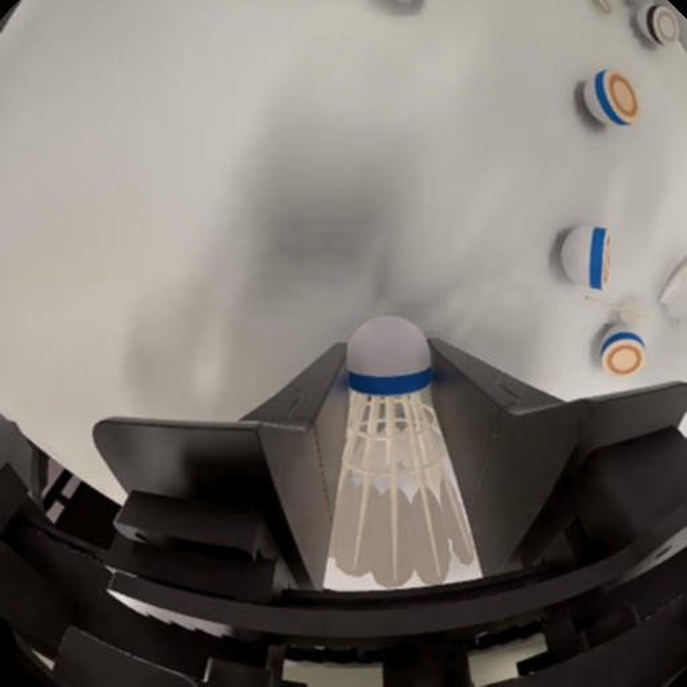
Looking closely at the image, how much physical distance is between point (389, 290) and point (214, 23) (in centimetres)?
13.3

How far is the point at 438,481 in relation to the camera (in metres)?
0.126

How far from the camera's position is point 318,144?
0.101 metres

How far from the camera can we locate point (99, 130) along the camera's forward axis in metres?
0.086

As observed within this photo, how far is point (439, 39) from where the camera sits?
3.33 inches

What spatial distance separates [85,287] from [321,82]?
128 mm

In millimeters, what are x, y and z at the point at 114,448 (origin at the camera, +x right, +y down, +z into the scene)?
(-33, 15, 37)

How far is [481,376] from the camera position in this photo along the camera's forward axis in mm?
71

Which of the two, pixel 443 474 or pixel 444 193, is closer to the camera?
pixel 443 474

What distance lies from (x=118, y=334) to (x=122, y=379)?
2.2 centimetres

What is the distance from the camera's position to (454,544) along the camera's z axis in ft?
0.270

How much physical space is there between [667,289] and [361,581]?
29.5cm

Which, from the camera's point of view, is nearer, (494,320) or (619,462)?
(619,462)

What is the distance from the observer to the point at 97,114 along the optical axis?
83mm

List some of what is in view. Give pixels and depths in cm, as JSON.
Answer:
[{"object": "blue-banded dome", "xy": [615, 106], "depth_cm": 7.5}, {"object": "shuttlecock", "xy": [405, 538], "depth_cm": 8.2}, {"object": "pale stemmed disc", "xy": [632, 313], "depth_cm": 13.4}]

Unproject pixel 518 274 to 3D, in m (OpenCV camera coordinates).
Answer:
(0.076, -0.030, 0.125)

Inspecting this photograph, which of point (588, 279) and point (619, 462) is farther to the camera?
point (588, 279)

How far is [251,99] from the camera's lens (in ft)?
0.300
